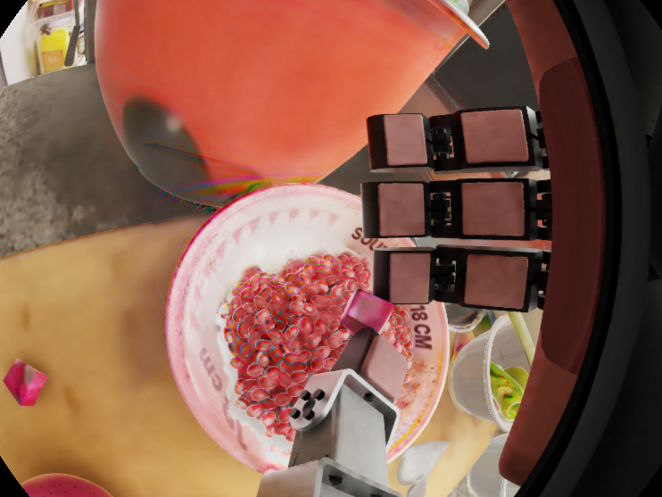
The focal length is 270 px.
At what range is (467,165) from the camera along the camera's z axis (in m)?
0.11

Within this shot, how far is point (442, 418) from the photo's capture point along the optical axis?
217mm

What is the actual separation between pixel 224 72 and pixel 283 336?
143mm

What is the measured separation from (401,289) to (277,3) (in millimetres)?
128

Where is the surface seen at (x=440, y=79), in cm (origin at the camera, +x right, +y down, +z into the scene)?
(13.5, -20.9, 27.2)

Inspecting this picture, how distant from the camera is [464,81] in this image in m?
0.25

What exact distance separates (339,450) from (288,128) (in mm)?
133

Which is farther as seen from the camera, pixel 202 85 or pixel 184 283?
pixel 184 283

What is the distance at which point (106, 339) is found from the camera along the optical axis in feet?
0.41

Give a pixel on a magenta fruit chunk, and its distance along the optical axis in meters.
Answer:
(376, 316), 0.116 meters

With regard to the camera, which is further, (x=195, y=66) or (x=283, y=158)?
(x=283, y=158)

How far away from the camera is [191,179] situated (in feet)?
0.50

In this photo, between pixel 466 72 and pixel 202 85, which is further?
pixel 466 72

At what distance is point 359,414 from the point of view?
0.271 feet

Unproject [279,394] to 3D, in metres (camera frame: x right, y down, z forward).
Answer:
(-0.028, 0.079, 0.131)

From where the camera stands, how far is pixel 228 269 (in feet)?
0.53

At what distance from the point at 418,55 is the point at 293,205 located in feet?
0.39

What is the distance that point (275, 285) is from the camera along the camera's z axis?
17.3 cm
